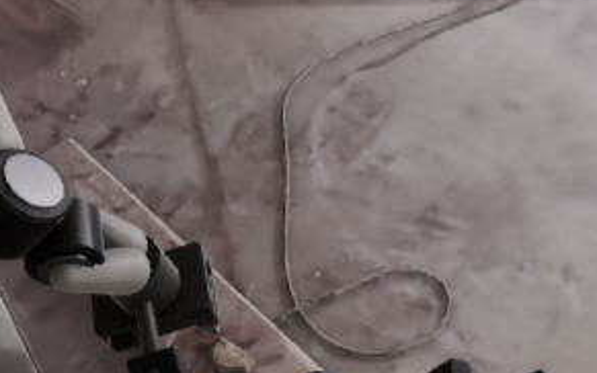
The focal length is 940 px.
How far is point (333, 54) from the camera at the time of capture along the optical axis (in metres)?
1.26

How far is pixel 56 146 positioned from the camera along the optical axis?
1.12 m

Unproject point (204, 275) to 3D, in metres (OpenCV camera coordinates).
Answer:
(-0.081, 0.078, 0.826)

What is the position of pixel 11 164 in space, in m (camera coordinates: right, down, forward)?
(-0.198, -0.014, 0.689)

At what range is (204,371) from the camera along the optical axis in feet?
3.23

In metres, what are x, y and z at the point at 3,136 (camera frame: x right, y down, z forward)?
(-0.209, -0.035, 0.708)

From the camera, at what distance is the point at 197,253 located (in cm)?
84.0

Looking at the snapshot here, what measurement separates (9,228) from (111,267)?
0.10 meters

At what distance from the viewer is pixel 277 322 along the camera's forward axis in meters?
1.04

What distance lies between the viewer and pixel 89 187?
43.23 inches

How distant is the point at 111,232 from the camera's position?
77.7 cm

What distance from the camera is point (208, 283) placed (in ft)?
2.70

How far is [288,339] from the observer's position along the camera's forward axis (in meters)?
1.01
